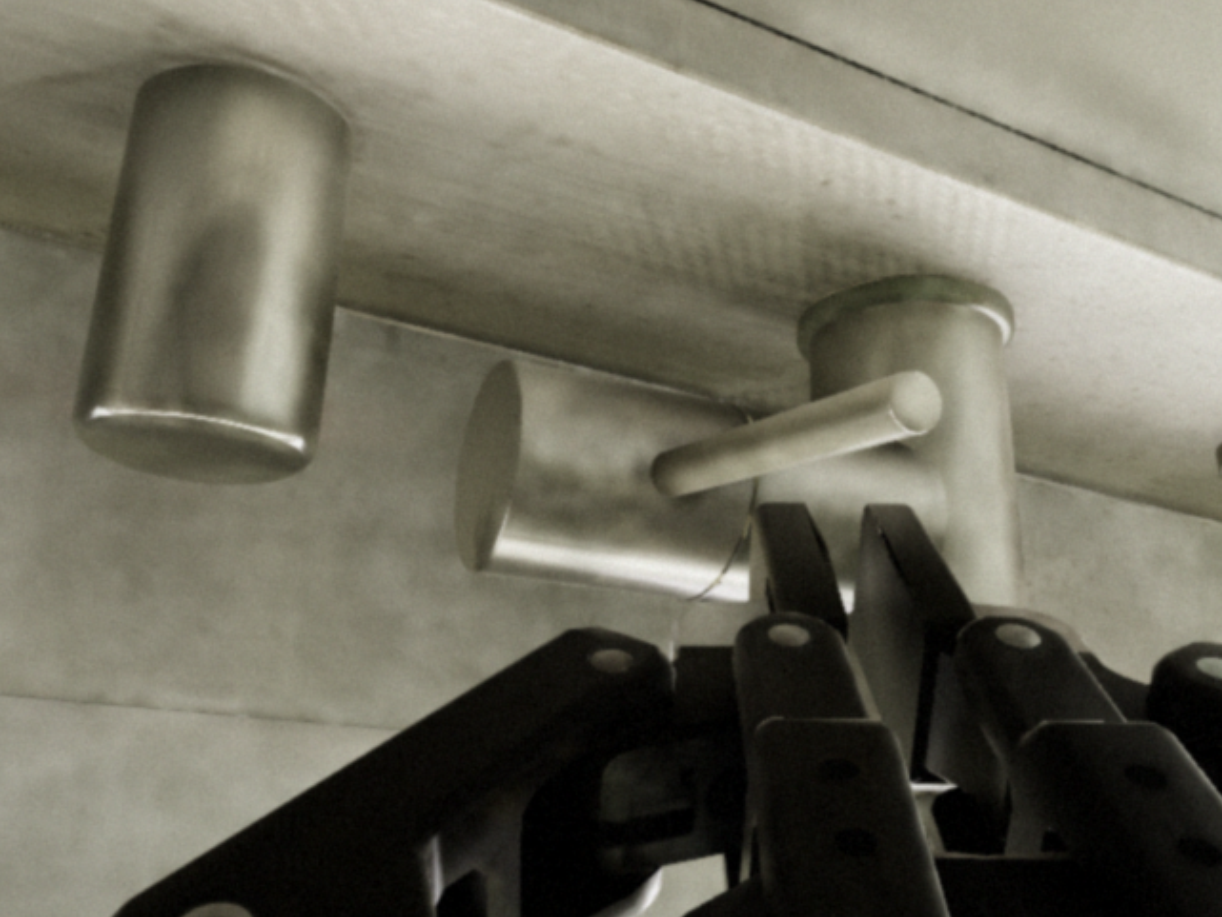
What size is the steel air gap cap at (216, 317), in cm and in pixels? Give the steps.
True span ≈ 7.5 cm
Edge pixels: (184, 480), (266, 72)
Apparent span = √((266 - 184)² + (480 - 72)²) = 416 px
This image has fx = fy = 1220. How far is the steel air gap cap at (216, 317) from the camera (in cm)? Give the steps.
Depth = focal length · true span / apparent span = 1220 · 7.5 / 416 = 22.0 cm
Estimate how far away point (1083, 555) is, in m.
0.421
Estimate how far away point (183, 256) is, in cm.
20.6
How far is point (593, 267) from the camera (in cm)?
28.7
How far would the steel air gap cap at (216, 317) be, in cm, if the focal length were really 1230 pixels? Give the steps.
Depth = focal length · true span / apparent span = 1230 · 7.5 / 416 = 22.2 cm
